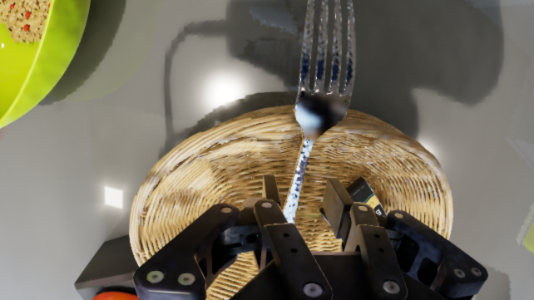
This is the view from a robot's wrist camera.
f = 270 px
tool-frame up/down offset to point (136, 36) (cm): up: 10
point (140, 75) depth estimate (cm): 20
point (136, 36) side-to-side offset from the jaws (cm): left: 12
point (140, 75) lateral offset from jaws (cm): left: 12
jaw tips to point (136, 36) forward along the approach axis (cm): 6
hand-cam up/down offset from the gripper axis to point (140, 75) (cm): up: 7
